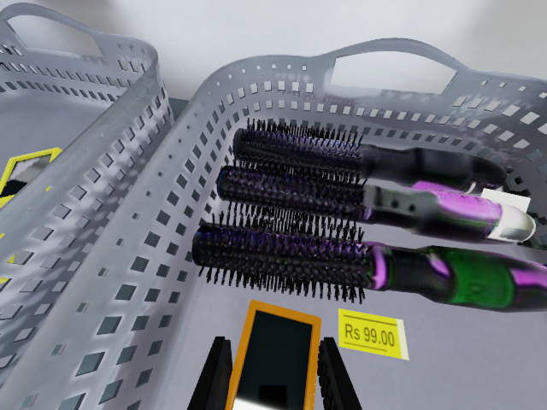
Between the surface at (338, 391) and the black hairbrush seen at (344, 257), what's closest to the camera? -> surface at (338, 391)
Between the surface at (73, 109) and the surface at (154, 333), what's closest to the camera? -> surface at (154, 333)
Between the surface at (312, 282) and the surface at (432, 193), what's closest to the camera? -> surface at (312, 282)
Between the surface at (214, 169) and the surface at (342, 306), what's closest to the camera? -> surface at (342, 306)
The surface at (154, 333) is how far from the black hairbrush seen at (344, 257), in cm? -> 10.8
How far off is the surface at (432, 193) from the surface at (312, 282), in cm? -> 10.1
